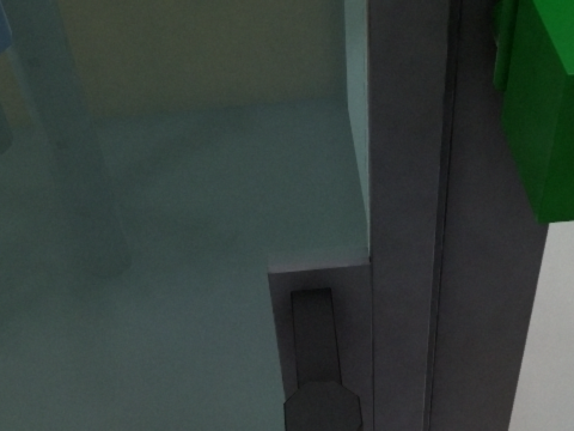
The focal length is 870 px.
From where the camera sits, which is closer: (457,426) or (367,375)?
(367,375)

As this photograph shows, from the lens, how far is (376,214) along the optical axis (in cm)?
15.7

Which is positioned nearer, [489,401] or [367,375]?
[367,375]

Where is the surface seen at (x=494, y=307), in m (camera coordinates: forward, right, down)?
(0.189, 0.045, 0.020)

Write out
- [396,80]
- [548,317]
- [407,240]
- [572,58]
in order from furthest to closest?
[548,317]
[407,240]
[396,80]
[572,58]

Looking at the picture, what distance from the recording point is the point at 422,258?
0.166 m

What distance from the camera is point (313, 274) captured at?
0.550ft

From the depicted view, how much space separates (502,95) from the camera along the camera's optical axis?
148 mm

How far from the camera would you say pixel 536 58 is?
0.116 m

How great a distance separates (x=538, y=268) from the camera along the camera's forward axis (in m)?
0.180

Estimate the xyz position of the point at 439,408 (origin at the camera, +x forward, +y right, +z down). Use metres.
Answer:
(0.216, 0.038, 0.048)

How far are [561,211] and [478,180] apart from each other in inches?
1.62

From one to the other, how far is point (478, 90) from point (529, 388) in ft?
0.659

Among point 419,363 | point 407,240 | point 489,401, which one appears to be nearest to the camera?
point 407,240

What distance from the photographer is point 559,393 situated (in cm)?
31.7

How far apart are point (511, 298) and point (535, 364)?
15.2cm

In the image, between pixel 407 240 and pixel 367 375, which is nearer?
pixel 407 240

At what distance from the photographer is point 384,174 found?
0.150 m

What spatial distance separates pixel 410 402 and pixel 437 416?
0.067ft

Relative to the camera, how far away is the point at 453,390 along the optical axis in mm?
211

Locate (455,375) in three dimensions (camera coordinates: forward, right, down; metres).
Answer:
(0.206, 0.040, 0.038)

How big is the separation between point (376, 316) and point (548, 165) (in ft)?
0.232

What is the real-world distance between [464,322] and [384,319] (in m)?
0.023
